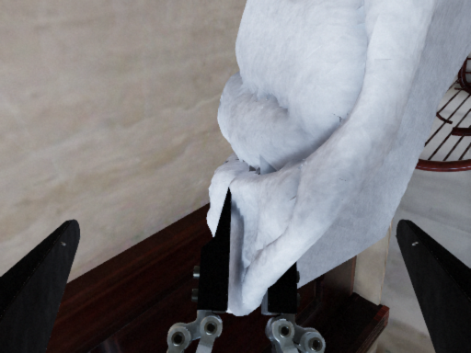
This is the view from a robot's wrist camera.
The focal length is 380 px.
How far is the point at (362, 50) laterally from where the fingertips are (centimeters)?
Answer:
Right 3.7 centimeters
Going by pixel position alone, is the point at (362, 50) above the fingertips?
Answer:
Yes
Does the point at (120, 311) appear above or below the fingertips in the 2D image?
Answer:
Below
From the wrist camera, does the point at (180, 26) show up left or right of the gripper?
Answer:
Left
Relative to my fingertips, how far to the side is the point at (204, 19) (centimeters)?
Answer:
Left 3.5 centimeters
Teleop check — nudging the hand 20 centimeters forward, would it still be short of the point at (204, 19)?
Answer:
Yes
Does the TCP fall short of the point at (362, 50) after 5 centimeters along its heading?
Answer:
No
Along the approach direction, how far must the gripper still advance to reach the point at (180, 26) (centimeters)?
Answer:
32.8 centimeters
